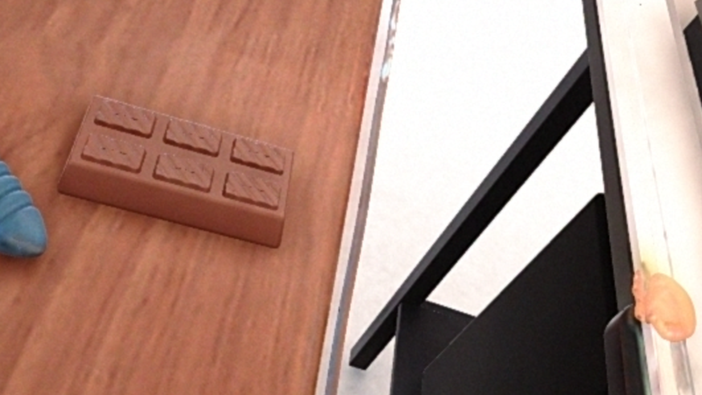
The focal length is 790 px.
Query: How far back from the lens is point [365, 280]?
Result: Roughly 114.6 cm
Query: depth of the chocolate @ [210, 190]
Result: Roughly 22.9 cm
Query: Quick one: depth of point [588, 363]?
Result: Roughly 56.1 cm
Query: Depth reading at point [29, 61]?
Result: Roughly 24.8 cm
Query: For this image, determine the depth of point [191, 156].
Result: Roughly 23.4 cm
